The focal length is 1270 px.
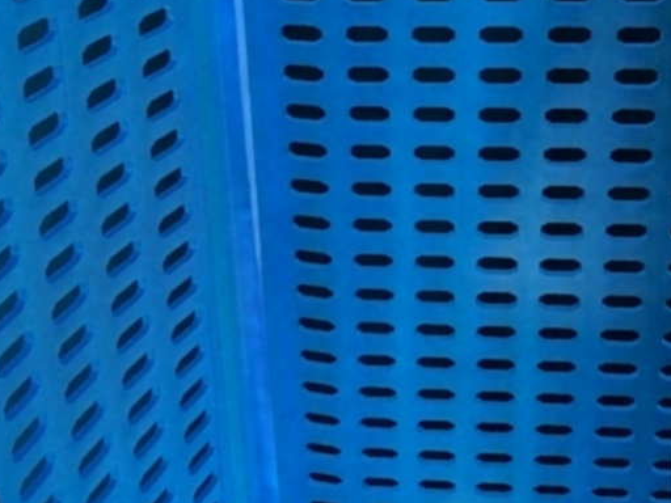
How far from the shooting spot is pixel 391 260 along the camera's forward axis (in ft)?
0.824

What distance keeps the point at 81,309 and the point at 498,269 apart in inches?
3.35

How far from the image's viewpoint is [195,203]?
0.771 ft

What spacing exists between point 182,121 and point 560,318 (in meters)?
0.082

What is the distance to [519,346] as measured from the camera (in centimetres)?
24.9

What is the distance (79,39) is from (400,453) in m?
0.115

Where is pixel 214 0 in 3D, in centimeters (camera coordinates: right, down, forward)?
(-2.2, -4.5, 22.6)

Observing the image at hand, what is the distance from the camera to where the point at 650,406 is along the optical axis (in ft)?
0.823

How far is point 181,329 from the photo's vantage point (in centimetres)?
26.4

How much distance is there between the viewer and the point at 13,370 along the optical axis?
189mm

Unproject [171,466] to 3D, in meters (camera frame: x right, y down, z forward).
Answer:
(-0.031, 0.041, 0.241)

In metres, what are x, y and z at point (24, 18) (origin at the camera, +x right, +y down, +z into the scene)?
(-0.044, -0.033, 0.179)

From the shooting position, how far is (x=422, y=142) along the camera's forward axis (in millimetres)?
232

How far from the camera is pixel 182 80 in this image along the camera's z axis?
0.224 meters

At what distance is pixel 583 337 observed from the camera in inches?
9.68
